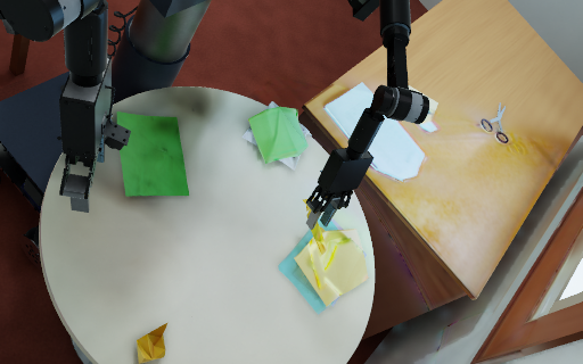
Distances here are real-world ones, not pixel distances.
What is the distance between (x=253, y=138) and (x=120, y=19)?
4.038 ft

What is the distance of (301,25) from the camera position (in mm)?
2953

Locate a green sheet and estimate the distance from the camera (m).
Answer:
[144, 163], 1.373 m

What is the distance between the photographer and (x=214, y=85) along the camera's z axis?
2536 mm

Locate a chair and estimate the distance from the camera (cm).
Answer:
(16, 64), 208.4 cm

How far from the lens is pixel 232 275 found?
4.437 ft

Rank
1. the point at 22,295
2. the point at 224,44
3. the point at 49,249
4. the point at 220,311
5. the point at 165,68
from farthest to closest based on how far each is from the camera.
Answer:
the point at 224,44 > the point at 22,295 > the point at 165,68 > the point at 220,311 > the point at 49,249

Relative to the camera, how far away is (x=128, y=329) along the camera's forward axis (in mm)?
1195

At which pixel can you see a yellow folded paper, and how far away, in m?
(152,340), 1.189 m

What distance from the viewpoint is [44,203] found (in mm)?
1231

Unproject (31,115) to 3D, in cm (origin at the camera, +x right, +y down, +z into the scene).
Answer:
(-78.2, -20.0, 180.9)

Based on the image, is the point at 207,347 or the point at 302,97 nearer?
the point at 207,347

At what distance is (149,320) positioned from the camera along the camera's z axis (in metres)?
1.223

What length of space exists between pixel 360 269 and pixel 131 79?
2.397 feet

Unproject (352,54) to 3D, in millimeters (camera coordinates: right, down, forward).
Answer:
(307, -646, 3034)

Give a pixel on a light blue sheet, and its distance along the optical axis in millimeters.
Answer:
(298, 275), 1427 millimeters

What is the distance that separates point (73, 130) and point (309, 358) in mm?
832

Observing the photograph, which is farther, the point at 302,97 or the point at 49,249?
the point at 302,97

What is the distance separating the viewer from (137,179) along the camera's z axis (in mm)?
1348

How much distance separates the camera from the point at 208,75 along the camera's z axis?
2546 mm

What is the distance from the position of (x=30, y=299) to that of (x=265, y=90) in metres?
1.314

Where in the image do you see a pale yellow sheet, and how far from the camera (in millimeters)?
(345, 270), 1493 millimeters
